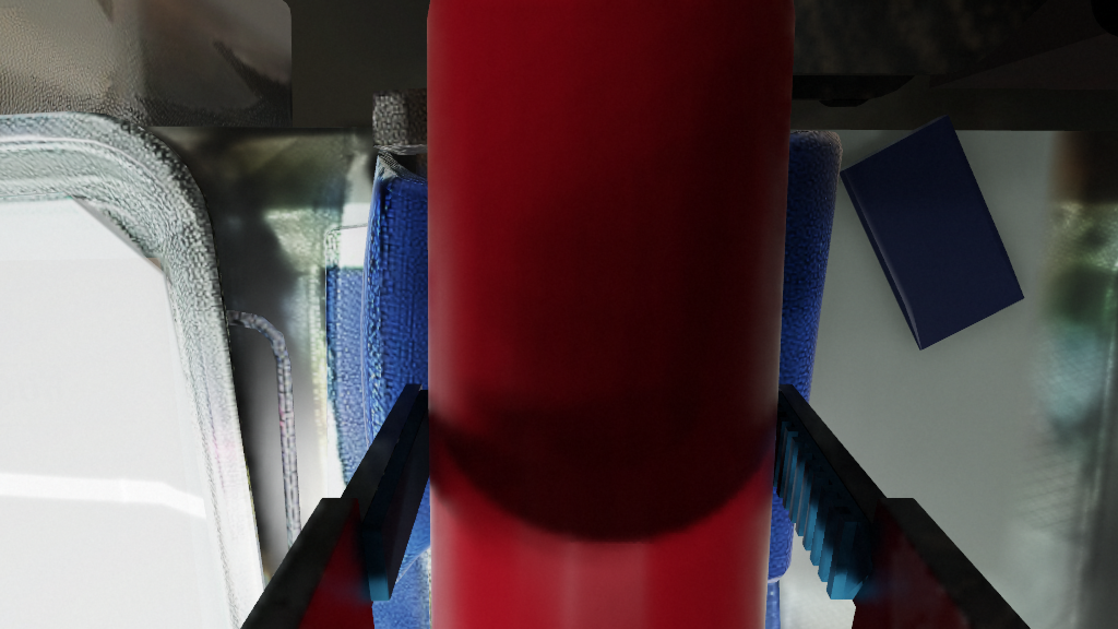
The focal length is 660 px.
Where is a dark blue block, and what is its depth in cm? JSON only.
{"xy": [946, 292], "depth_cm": 20.8}
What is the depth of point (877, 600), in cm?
10.4
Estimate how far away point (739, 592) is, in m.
0.127
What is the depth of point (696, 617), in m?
0.121
